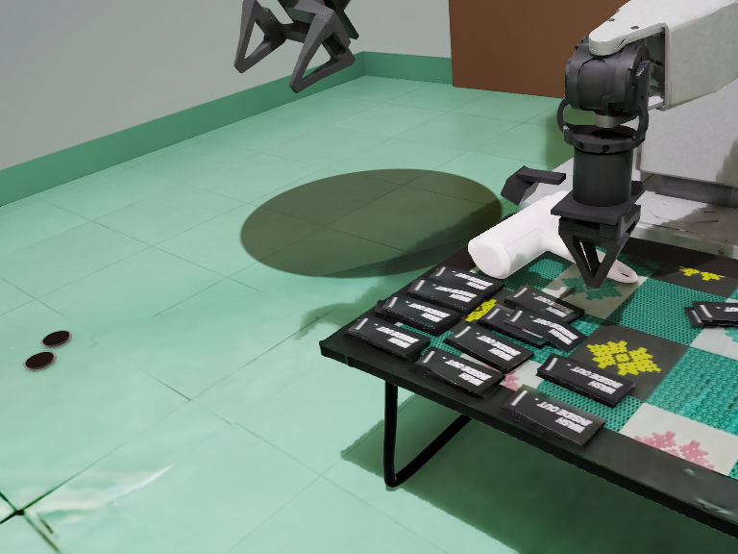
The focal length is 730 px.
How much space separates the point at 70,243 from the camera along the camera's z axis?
72.52 inches

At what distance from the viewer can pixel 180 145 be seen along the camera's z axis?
2497 mm

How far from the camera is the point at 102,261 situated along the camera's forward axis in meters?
1.730

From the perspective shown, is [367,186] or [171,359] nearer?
[171,359]

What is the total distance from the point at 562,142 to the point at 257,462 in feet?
4.731

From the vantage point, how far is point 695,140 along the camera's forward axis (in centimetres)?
105.1

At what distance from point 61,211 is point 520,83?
1584 millimetres

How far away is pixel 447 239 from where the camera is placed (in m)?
1.639

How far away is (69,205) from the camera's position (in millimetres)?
2091

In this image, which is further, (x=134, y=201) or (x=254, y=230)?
(x=134, y=201)

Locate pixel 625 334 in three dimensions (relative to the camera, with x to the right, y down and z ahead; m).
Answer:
(0.282, 0.063, 0.804)

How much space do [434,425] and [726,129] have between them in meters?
0.588

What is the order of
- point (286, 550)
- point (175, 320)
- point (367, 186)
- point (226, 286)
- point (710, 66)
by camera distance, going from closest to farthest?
point (710, 66), point (286, 550), point (175, 320), point (226, 286), point (367, 186)

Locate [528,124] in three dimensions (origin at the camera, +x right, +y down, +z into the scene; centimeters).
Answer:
(50.1, -48.0, 230.1)

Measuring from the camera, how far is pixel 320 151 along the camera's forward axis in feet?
7.487

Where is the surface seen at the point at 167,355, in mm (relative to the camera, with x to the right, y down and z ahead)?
(-368, 143, 1335)

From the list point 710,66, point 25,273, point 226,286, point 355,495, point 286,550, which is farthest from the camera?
point 25,273

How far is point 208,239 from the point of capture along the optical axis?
1.779 m

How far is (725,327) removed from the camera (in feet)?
2.611

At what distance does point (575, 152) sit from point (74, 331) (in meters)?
1.095

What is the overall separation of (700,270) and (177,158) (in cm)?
183.6

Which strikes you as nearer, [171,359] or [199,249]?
[171,359]

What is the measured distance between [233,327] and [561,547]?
75.3 centimetres
